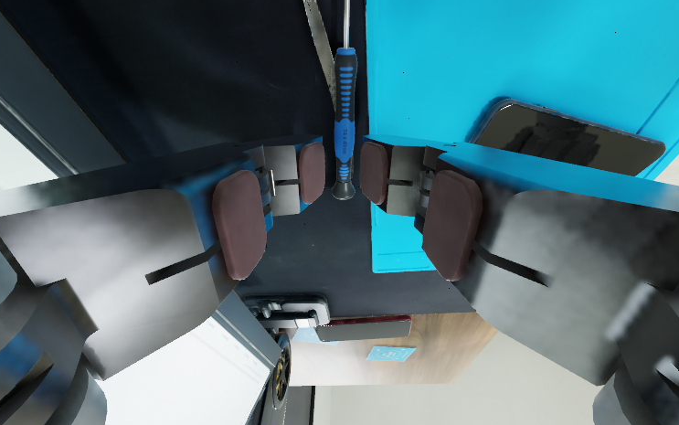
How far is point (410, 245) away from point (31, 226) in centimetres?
24.9

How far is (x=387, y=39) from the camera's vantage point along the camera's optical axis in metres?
0.129

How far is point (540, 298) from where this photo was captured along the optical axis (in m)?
0.047

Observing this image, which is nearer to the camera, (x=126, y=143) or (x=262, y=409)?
(x=126, y=143)

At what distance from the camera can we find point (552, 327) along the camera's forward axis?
0.047m

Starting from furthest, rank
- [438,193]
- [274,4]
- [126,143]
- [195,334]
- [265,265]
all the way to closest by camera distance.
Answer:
[265,265], [126,143], [195,334], [274,4], [438,193]

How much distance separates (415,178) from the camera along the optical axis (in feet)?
0.339

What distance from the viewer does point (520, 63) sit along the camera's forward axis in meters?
0.137

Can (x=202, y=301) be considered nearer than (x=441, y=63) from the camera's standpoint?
Yes

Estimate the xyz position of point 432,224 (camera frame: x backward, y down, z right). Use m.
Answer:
(-0.073, 0.004, 0.029)

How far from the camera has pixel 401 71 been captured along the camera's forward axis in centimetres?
14.0

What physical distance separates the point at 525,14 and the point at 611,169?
0.139m

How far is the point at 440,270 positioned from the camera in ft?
0.227

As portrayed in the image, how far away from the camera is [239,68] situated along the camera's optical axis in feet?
0.459

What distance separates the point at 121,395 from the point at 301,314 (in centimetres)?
22.0

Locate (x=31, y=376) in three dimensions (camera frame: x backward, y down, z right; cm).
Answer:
(-2.9, 2.1, -4.0)

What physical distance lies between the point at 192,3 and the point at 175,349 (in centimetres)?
19.4
